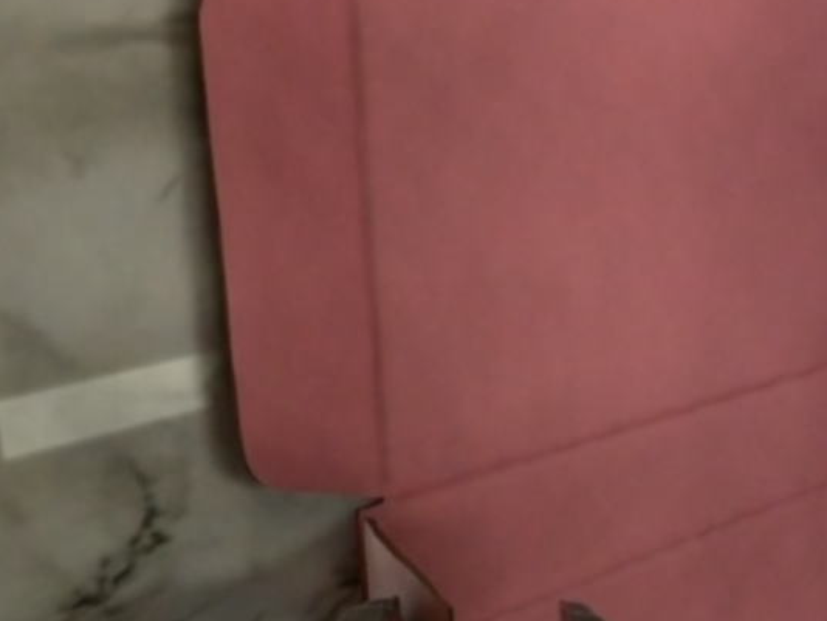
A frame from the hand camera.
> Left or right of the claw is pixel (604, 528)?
Right
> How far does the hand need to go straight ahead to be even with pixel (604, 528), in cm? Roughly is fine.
4 centimetres
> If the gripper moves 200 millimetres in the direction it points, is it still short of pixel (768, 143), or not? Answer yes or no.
No
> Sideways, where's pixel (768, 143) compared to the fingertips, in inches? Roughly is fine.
2 inches right
